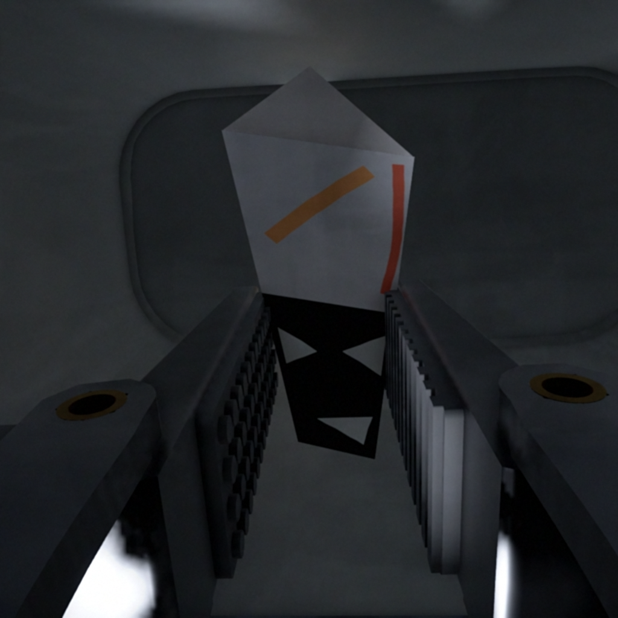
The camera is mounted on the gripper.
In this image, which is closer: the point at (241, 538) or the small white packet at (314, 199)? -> the point at (241, 538)
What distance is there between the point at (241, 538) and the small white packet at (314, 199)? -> 5.9 cm
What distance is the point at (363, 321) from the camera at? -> 10.3 cm
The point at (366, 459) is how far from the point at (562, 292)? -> 15.0 cm
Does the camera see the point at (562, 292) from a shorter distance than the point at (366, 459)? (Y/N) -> N
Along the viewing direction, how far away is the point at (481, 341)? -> 6.9 cm
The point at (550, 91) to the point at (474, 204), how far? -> 6.0 cm
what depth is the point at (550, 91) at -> 24.2 cm
